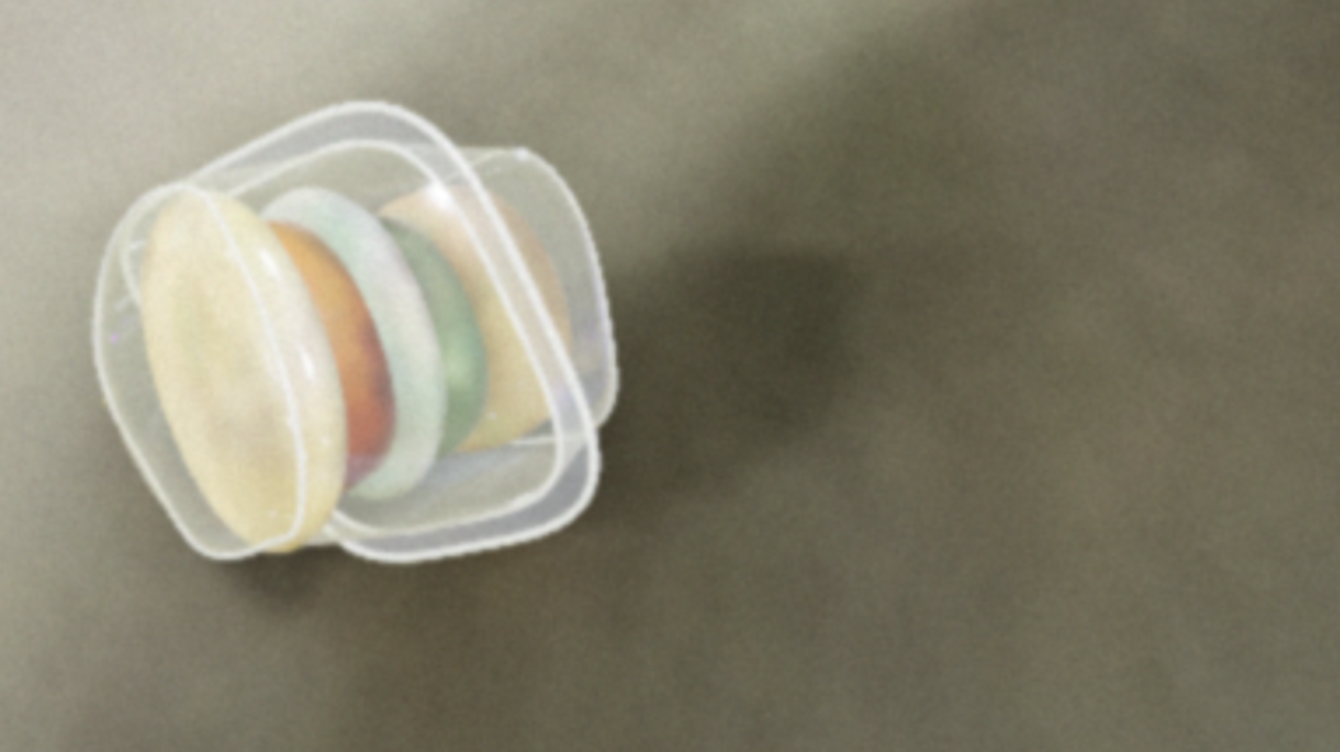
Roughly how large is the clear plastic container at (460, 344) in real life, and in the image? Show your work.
Real size ≈ 3.9 cm
Edge pixels: (95, 332), (612, 332)
Apparent size = 612 − 95 = 517 px
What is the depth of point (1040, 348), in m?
0.113
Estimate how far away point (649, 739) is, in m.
0.085
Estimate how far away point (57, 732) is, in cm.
8.4
